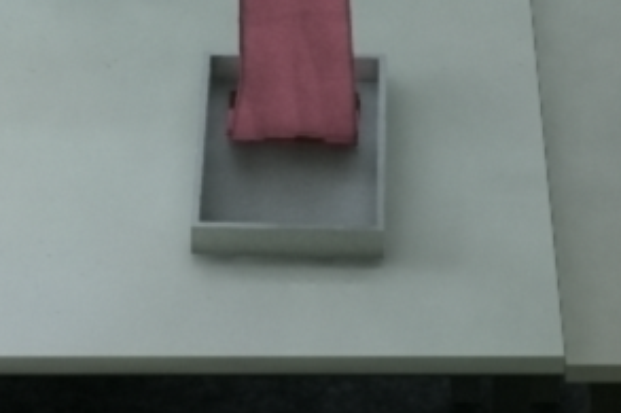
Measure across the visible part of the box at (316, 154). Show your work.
Real size ~ 20.6 cm
Endpoints: (195, 153), (385, 156)
Size in the image = sqrt((385 - 195)**2 + (156 - 153)**2) = 190 px
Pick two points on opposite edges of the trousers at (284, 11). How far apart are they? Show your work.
Real size ~ 11.9 cm
Endpoints: (239, 9), (351, 14)
Size in the image = sqrt((351 - 239)**2 + (14 - 9)**2) = 112 px
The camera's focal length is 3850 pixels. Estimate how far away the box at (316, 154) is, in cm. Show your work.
Distance from the camera = focal length * real size / size in the image = 3850 * 20.6 / 190 = 417.4 cm
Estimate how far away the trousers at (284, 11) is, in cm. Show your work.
Distance from the camera = focal length * real size / size in the image = 3850 * 11.9 / 112 = 409.1 cm
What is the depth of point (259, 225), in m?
4.08
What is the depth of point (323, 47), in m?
4.09
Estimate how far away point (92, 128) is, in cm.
428.2
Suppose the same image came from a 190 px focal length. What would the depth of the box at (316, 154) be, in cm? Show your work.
Distance from the camera = focal length * real size / size in the image = 190 * 20.6 / 190 = 20.6 cm
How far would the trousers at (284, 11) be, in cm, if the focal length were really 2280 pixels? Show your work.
Distance from the camera = focal length * real size / size in the image = 2280 * 11.9 / 112 = 242.2 cm
